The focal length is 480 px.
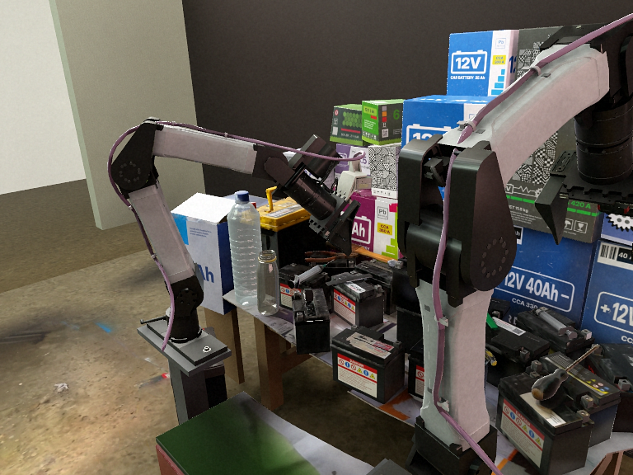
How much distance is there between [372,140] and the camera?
1.118 m

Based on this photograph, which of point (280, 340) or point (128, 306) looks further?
point (128, 306)

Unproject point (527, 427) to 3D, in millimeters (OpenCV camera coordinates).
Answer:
(300, 271, 689)

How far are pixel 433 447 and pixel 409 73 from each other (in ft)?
5.170

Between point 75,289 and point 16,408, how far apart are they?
0.782 m

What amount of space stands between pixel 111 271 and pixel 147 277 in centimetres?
20.8

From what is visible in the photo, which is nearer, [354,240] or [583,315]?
[583,315]

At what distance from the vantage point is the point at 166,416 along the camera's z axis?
131.6 centimetres

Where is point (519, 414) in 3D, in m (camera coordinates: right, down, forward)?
(0.294, 0.256, 0.700)

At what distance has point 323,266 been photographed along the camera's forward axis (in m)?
1.130

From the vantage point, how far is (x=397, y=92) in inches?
75.03

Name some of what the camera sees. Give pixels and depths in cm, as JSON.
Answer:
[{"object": "black battery", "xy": [560, 448], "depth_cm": 65.2}]

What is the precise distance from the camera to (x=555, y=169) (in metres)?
0.647

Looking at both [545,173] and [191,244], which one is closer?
[545,173]

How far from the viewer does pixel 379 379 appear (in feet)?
2.659

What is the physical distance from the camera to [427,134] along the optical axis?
1.017 metres

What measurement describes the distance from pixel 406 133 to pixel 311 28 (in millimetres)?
1322

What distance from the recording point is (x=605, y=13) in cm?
133.6
